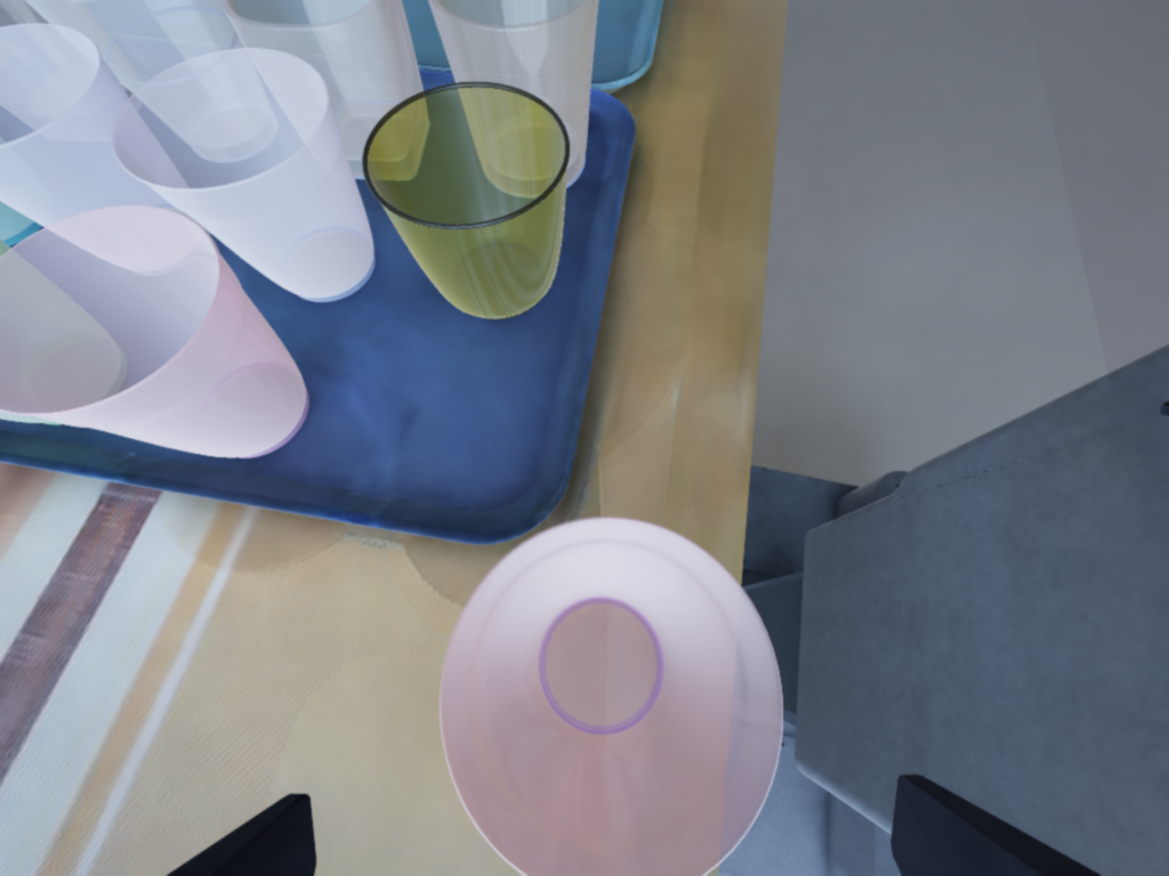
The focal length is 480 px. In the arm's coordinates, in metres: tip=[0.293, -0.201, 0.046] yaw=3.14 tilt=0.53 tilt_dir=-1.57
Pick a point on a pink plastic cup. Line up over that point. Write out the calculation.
Pink plastic cup: pixel (569, 715)
Where the gripper would land: (594, 712)
Error right in the picture ≈ -0.009 m
Error up in the picture ≈ -0.001 m
Picture right, in the arm's axes = (cos(yaw), sin(yaw)) = (cos(3.14), sin(3.14)) = (-1.000, 0.002)
Picture up, in the arm's axes = (-sin(yaw), cos(yaw)) = (-0.002, -1.000)
Move = error right * picture right + error up * picture up = -0.009 * (-1.000, 0.002) + (-0.001) * (-0.002, -1.000) = (0.009, 0.001) m
New position = tip + move = (0.293, -0.201) + (0.009, 0.001) = (0.302, -0.200) m
Length of the move = sqrt(0.009^2 + 0.001^2) = 0.009 m
Lined up before moving (within 0.02 m)? 0.009 < 0.02, so yes
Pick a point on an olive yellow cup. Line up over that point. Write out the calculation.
Olive yellow cup: pixel (478, 238)
Where the gripper would land: (594, 712)
Error right in the picture ≈ -0.039 m
Error up in the picture ≈ 0.150 m
Picture right, in the arm's axes = (cos(yaw), sin(yaw)) = (cos(3.14), sin(3.14)) = (-1.000, 0.002)
Picture up, in the arm's axes = (-sin(yaw), cos(yaw)) = (-0.002, -1.000)
Move = error right * picture right + error up * picture up = -0.039 * (-1.000, 0.002) + 0.150 * (-0.002, -1.000) = (0.039, -0.150) m
New position = tip + move = (0.293, -0.201) + (0.039, -0.150) = (0.332, -0.351) m
Length of the move = sqrt(0.039^2 + (-0.150)^2) = 0.155 m
Lined up before moving (within 0.02 m)? 0.155 >= 0.02, so no
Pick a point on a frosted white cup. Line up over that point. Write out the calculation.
Frosted white cup: pixel (243, 119)
Where the gripper would land: (594, 712)
Error right in the picture ≈ -0.145 m
Error up in the picture ≈ 0.224 m
Picture right, in the arm's axes = (cos(yaw), sin(yaw)) = (cos(3.14), sin(3.14)) = (-1.000, 0.002)
Picture up, in the arm's axes = (-sin(yaw), cos(yaw)) = (-0.002, -1.000)
Move = error right * picture right + error up * picture up = -0.145 * (-1.000, 0.002) + 0.224 * (-0.002, -1.000) = (0.145, -0.224) m
New position = tip + move = (0.293, -0.201) + (0.145, -0.224) = (0.438, -0.425) m
Length of the move = sqrt(0.145^2 + (-0.224)^2) = 0.267 m
Lined up before moving (within 0.02 m)? 0.267 >= 0.02, so no
